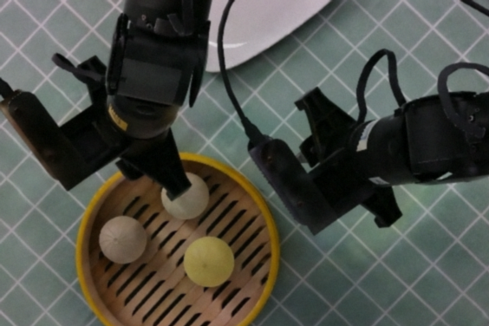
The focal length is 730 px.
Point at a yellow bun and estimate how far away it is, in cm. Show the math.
Position in the image: (204, 253)
Edge pixels: (183, 261), (233, 261)
Span in pixels = 233 - 183 = 50 px
Real span ≈ 5.4 cm
Depth = focal length × real span / span in pixels = 730 × 5.4 / 50 = 78.8 cm
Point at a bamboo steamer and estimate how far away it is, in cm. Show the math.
Position in the image: (101, 210)
Edge pixels: (80, 285), (276, 226)
Span in pixels = √((276 - 80)² + (285 - 226)²) = 205 px
Real span ≈ 22.4 cm
Depth = focal length × real span / span in pixels = 730 × 22.4 / 205 = 79.8 cm
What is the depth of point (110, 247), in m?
0.786
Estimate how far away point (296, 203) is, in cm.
60.2
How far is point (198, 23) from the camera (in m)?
0.494
